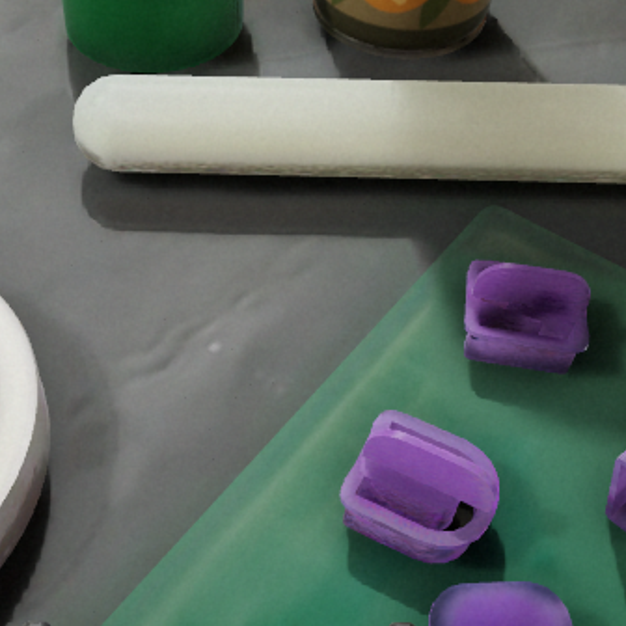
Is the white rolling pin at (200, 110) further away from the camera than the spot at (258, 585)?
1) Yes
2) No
1
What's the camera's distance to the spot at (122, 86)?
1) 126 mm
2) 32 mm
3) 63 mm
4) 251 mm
4
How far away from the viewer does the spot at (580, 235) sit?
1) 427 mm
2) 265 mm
2
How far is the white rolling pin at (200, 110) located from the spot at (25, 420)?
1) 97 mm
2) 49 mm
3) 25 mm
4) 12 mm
1
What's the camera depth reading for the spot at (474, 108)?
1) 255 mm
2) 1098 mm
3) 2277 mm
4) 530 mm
1
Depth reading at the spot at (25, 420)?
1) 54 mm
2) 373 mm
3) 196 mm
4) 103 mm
3
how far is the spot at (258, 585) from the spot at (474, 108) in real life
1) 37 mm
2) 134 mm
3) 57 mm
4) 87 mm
2
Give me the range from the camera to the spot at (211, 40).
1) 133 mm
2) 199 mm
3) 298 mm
3
